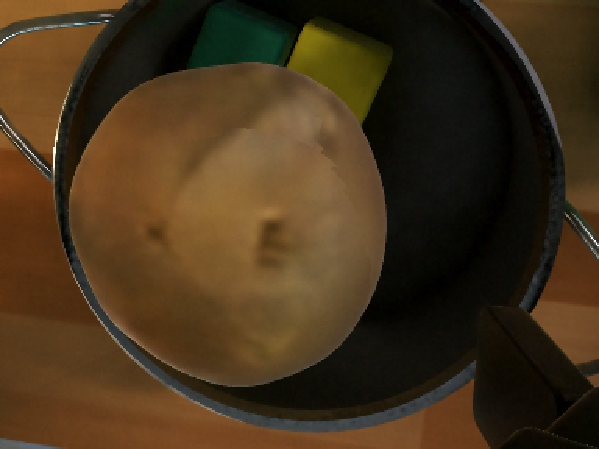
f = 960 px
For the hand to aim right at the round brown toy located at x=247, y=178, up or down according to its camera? up
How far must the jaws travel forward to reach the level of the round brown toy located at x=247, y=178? ~0.041 m
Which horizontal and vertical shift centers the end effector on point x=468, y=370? right: 0.062 m; down: 0.037 m
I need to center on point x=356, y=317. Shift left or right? right
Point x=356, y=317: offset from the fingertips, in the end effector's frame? right: 0.034 m; down: 0.024 m; forward: 0.061 m
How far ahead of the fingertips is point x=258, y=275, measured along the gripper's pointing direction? ~0.042 m
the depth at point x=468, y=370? ~0.244 m
